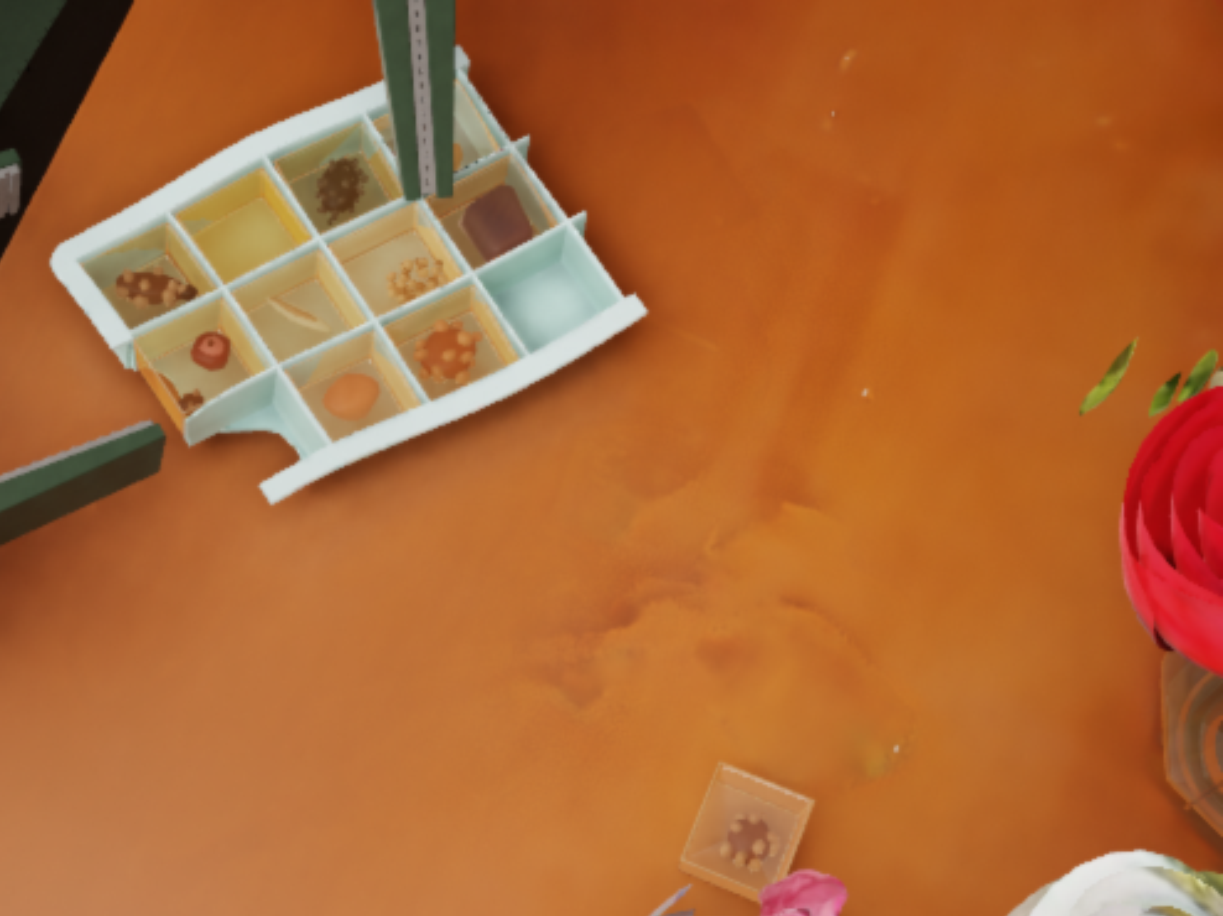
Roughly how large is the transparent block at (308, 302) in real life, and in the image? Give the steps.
True size ≈ 3.1 cm
Edge pixels: (255, 329), (344, 284)
Size in pixels = √((344 − 255)² + (329 − 284)²) = 100 px
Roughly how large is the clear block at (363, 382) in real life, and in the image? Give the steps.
True size ≈ 3.1 cm
Edge pixels: (309, 409), (398, 365)
Size in pixels = √((398 − 309)² + (409 − 365)²) = 99 px
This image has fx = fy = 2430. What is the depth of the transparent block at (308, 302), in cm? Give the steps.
Distance = focal length × true size ÷ size in pixels = 2430 × 3.1 ÷ 100 = 75.3 cm
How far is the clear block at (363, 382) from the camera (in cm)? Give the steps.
Distance = focal length × true size ÷ size in pixels = 2430 × 3.1 ÷ 99 = 76.1 cm
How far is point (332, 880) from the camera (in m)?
0.694
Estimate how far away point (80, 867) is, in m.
0.693
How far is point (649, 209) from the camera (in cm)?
76.8
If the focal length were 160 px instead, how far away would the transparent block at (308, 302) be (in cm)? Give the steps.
Distance = focal length × true size ÷ size in pixels = 160 × 3.1 ÷ 100 = 5.0 cm
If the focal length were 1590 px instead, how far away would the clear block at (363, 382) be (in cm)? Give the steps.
Distance = focal length × true size ÷ size in pixels = 1590 × 3.1 ÷ 99 = 49.8 cm
